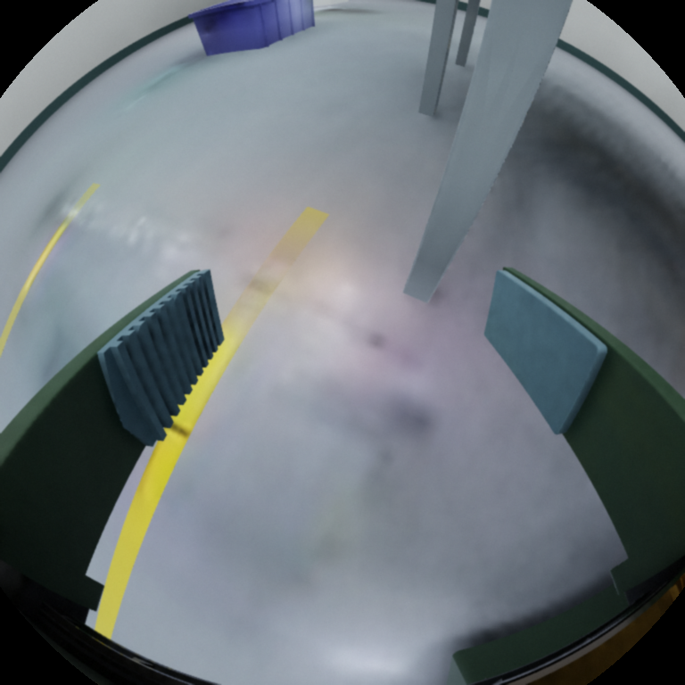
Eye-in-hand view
Depth reading at the point at x=623, y=506 (cm)? Answer: 2.8 cm
Depth reading at the point at x=582, y=152 (cm)? Answer: 58.9 cm
Depth reading at the point at x=24, y=301 (cm)? Answer: 47.1 cm
Depth reading at the point at x=493, y=450 (cm)? Answer: 36.0 cm
Depth reading at the point at x=432, y=170 (cm)? Answer: 51.8 cm
